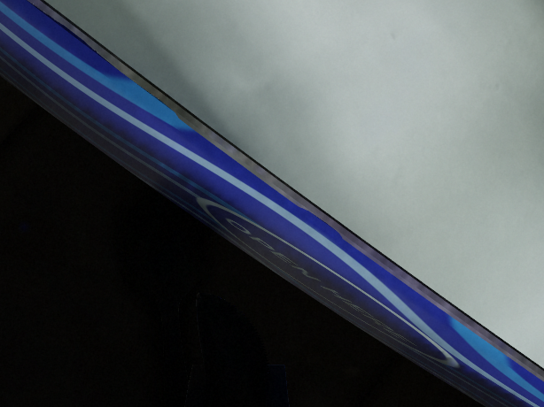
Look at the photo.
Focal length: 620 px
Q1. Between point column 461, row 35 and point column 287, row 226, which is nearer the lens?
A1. point column 287, row 226

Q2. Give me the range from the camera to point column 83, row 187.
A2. 303 millimetres

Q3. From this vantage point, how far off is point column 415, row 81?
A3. 340 millimetres

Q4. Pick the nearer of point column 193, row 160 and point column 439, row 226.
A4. point column 193, row 160

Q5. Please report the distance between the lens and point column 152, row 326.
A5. 311 millimetres

